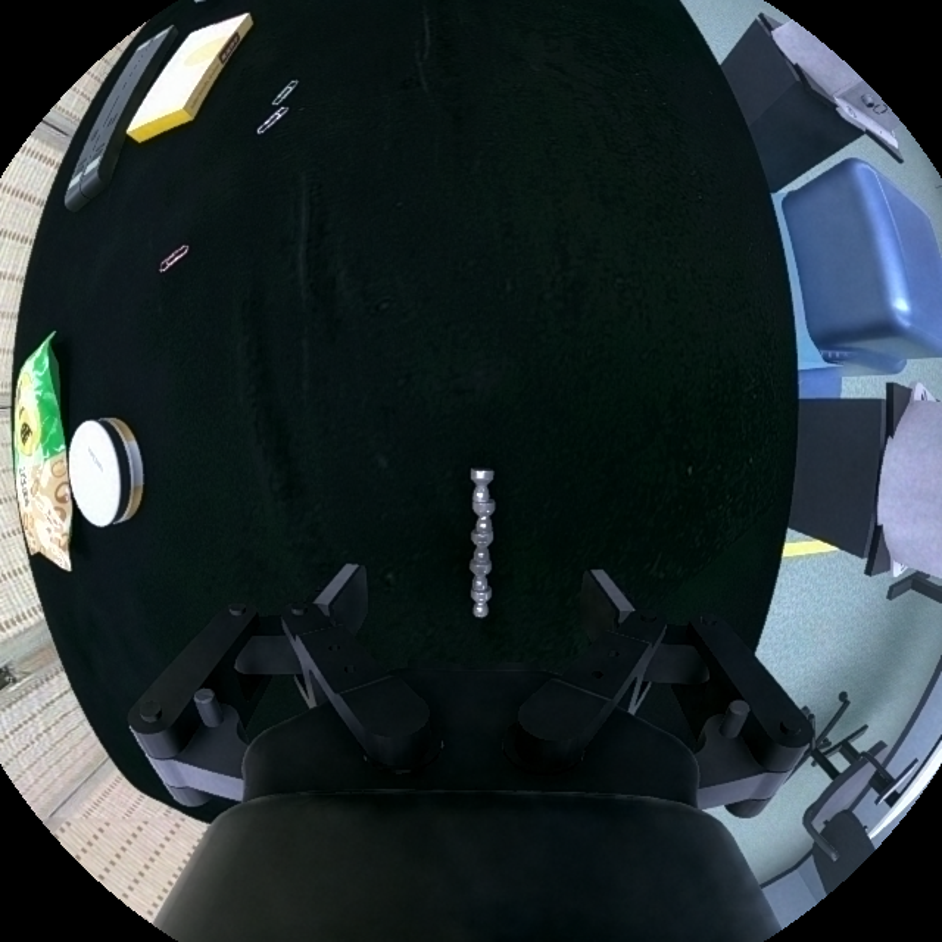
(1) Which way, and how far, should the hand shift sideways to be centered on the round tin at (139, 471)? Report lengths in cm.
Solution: left: 22.6
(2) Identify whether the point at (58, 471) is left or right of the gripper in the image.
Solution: left
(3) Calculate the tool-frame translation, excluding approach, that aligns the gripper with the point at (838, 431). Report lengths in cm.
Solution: right: 34.3; up: 7.0
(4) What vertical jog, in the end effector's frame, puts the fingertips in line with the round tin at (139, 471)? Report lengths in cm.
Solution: up: 4.0
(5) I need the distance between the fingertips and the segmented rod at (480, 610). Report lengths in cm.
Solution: 5.2
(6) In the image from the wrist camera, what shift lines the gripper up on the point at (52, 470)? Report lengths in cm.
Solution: left: 34.9; up: 4.3
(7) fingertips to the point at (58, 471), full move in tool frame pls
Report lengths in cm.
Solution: left: 34.5; up: 4.1; forward: 3.6
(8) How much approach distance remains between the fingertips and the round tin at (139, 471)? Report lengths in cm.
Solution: 4.4
